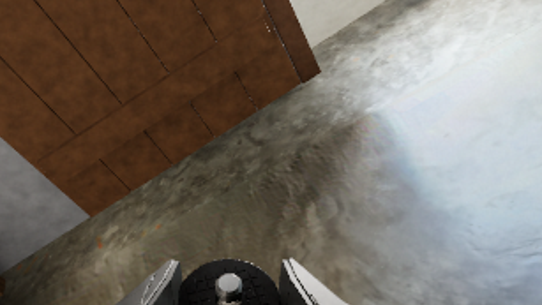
depth at the spot at pixel 85,76	3.9 feet
closer to camera (the spot at pixel 212,103 vs the spot at pixel 73,69)	the spot at pixel 73,69
camera-to-spot at pixel 120,163 distance	4.5 feet
distance from camera to the spot at pixel 191,34	4.1 feet
